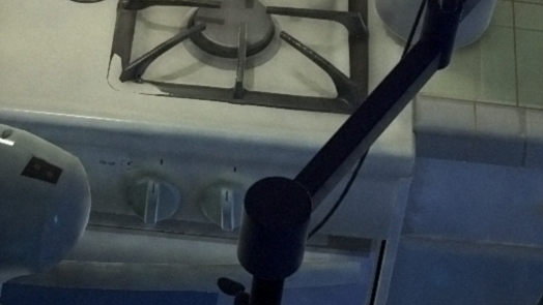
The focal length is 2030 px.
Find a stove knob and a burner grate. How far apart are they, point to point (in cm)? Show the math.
Stove knob: at (147, 201), depth ≈ 201.0 cm
Burner grate: at (346, 104), depth ≈ 204.7 cm
Gap across the image ≈ 21.9 cm
Depth gap = 204.7 - 201.0 = 3.7 cm
Distance = sqrt(gap across the image^2 + depth gap^2) = sqrt(21.9^2 + 3.7^2) = 22.2 cm
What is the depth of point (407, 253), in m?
2.224
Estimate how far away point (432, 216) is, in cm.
217.4
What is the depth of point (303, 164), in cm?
202.0
